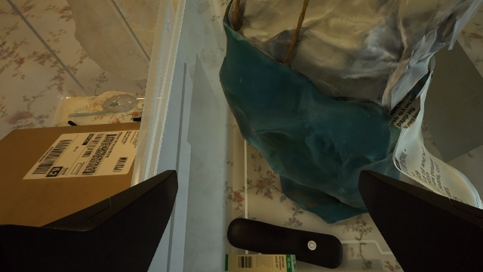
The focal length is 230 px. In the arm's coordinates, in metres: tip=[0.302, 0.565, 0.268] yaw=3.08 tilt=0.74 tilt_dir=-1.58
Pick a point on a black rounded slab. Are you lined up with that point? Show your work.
Black rounded slab: at (241, 228)
Spot straight below the gripper: (261, 221)
Offset right in the picture ~ -0.034 m
Offset up in the picture ~ -0.013 m
Picture right, in the arm's axes = (cos(yaw), sin(yaw)) = (cos(3.08), sin(3.08)) = (-0.998, 0.062)
Picture up, in the arm's axes = (-sin(yaw), cos(yaw)) = (-0.062, -0.998)
Move = offset right * picture right + offset up * picture up = -0.034 * (-0.998, 0.062) + (-0.013) * (-0.062, -0.998) = (0.035, 0.011) m
Target = tip + move = (0.302, 0.565) + (0.035, 0.011) = (0.337, 0.576) m
Length of the move = sqrt(0.035**2 + 0.011**2) = 0.037 m
Lined up (within 0.02 m)? 0.037 >= 0.02, so no
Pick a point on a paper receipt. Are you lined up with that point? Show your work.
Paper receipt: at (414, 160)
Spot straight below the gripper: (261, 221)
Offset right in the picture ~ 0.160 m
Offset up in the picture ~ 0.049 m
Picture right, in the arm's axes = (cos(yaw), sin(yaw)) = (cos(3.08), sin(3.08)) = (-0.998, 0.062)
Picture up, in the arm's axes = (-sin(yaw), cos(yaw)) = (-0.062, -0.998)
Move = offset right * picture right + offset up * picture up = 0.160 * (-0.998, 0.062) + 0.049 * (-0.062, -0.998) = (-0.163, -0.039) m
Target = tip + move = (0.302, 0.565) + (-0.163, -0.039) = (0.139, 0.526) m
Length of the move = sqrt((-0.163)**2 + (-0.039)**2) = 0.168 m
Lined up (within 0.02 m)? 0.168 >= 0.02, so no
